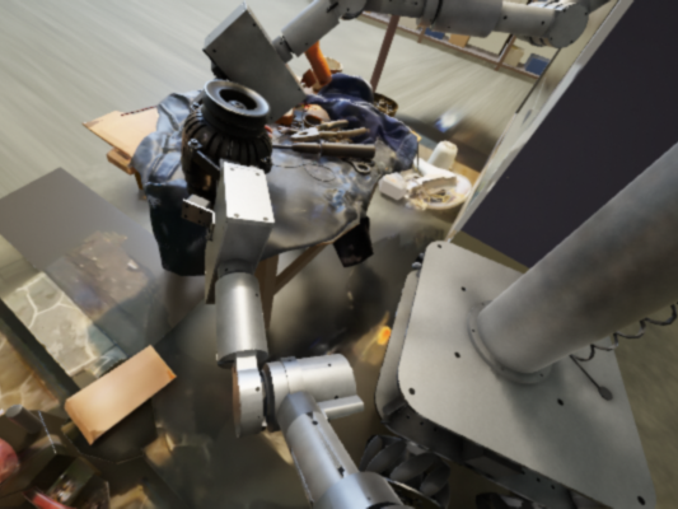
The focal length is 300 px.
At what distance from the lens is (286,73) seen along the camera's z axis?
487 millimetres

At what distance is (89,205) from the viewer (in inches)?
39.53

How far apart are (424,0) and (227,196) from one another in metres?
0.453

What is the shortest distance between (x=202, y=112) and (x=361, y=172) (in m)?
0.366

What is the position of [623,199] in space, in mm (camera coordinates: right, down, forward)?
(391, -76, 432)

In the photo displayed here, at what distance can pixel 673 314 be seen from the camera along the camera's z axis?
0.522 metres

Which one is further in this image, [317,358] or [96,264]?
[96,264]

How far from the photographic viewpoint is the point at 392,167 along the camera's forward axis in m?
0.759

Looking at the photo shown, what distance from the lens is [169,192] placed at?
514mm

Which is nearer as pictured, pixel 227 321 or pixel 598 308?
pixel 227 321

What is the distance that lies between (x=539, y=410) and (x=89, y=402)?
3.003 feet

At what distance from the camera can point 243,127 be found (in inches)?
16.32

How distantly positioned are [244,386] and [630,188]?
546 millimetres

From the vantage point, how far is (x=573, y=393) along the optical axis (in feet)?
2.129

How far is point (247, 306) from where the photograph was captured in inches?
10.92

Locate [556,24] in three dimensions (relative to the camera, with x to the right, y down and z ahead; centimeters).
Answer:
(35.1, -37.2, 50.5)
